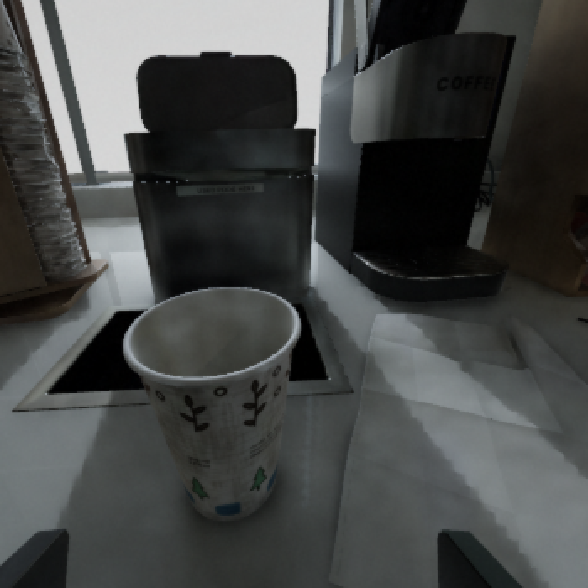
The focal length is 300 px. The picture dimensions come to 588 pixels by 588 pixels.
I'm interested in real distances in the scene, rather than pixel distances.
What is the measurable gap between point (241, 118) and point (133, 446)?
0.442 meters

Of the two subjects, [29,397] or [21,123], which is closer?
[29,397]

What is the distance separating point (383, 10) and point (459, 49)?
12.9 centimetres

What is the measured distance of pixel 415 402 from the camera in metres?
0.261

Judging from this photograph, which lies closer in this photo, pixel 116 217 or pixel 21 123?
pixel 21 123

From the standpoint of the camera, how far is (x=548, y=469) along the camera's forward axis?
21.8 centimetres

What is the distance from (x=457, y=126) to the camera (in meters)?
0.327

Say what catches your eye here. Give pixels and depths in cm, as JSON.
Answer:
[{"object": "bin", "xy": [247, 163], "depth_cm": 35.3}, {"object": "drip tray", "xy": [409, 286], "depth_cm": 40.8}, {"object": "coffee maker", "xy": [405, 187], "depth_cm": 46.8}]

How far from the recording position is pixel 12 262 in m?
0.336

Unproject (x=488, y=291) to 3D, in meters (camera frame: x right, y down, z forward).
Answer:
(0.250, -0.009, 0.432)

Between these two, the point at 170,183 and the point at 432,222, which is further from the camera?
the point at 432,222

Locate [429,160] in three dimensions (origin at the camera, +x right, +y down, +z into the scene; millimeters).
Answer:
(193, -203, 459)

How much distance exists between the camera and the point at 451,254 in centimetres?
48.4

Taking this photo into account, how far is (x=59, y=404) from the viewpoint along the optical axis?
0.788ft

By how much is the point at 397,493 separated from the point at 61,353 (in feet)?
1.103

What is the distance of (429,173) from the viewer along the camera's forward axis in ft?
1.534

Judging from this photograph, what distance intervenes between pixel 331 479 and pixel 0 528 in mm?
196

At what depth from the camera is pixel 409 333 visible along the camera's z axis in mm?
347
